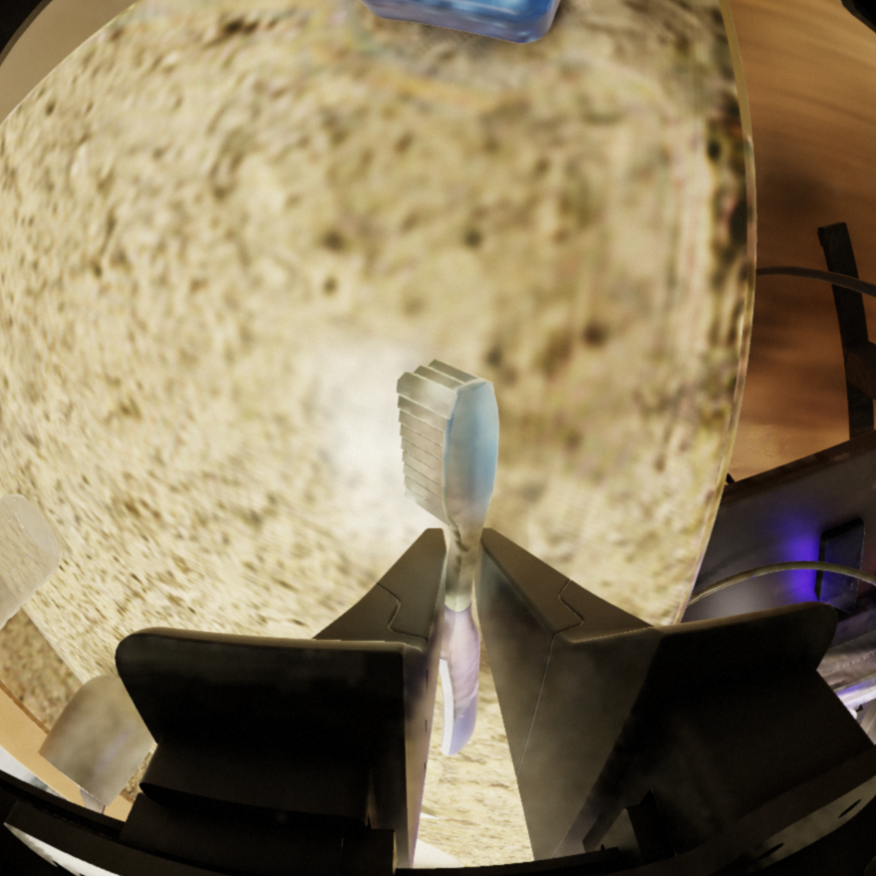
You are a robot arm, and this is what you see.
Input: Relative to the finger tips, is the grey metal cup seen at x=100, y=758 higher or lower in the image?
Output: In the image, the grey metal cup seen at x=100, y=758 appears lower than the finger tips.
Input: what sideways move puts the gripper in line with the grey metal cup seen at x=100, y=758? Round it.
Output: Laterally, the grey metal cup seen at x=100, y=758 lies away from the gripper tips by 27cm to the left.
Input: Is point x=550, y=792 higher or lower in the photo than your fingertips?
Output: Point x=550, y=792 is lower in the photo.
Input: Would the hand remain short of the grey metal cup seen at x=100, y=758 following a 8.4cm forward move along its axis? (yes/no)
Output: No
